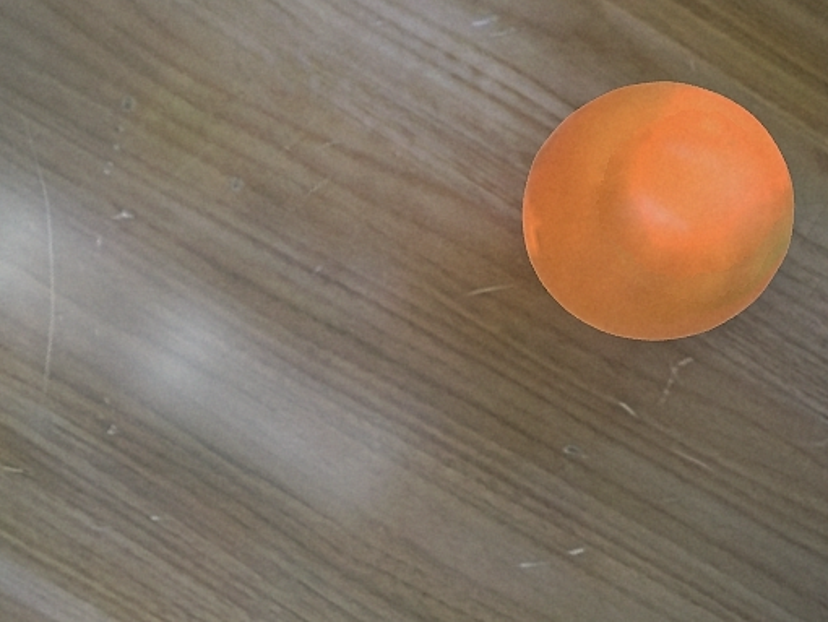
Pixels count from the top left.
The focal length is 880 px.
**Question:** Determine the physical width of the orange ball.
**Answer:** 7.2 cm

